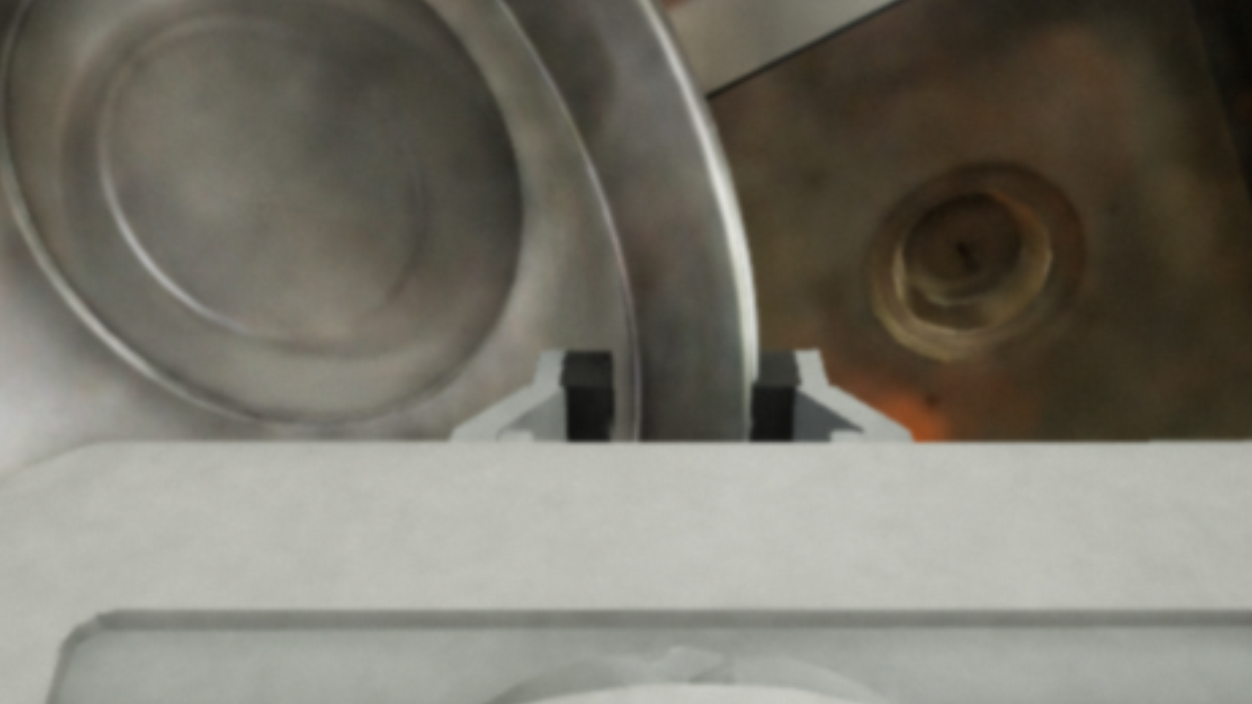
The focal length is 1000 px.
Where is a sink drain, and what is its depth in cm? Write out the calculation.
Location: (956, 279)
Edge pixels: (896, 281), (1049, 243)
Size in the image = sqrt((1049 - 896)^2 + (281 - 243)^2) = 158 px
Real size: about 8.3 cm
Depth = focal length * real size / size in the image = 1000 * 8.3 / 158 = 52.5 cm
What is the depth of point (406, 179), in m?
0.290
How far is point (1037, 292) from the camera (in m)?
0.545
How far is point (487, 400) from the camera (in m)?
0.304
